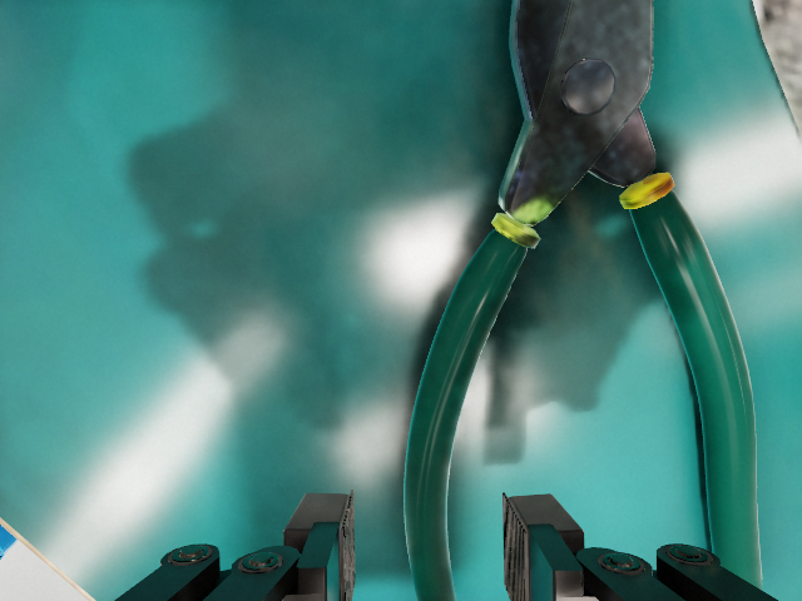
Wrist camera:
Prompt: Given the wrist camera frame, should the end effector be moved up or down to point directly at the surface at (x=793, y=324)?
Response: up

Prompt: How far must the end effector move forward until its tips are level with the surface at (x=316, y=470)? [mm]
Response: roughly 20 mm

Prompt: how to center the jaws on the surface at (x=316, y=470)? left or right, up or down, how much
[mm]
Response: left: 24 mm, up: 6 mm

Prompt: What left-right shift would put the TCP in line with the surface at (x=639, y=492)? [mm]
Response: right: 49 mm

Prompt: The surface at (x=793, y=324) — left of the gripper or not? Return a boolean.
Response: false

Prompt: If the end effector travels 10 mm straight along where it's pointed, does it stop short of the surface at (x=639, y=492)? Return a boolean.
Response: true

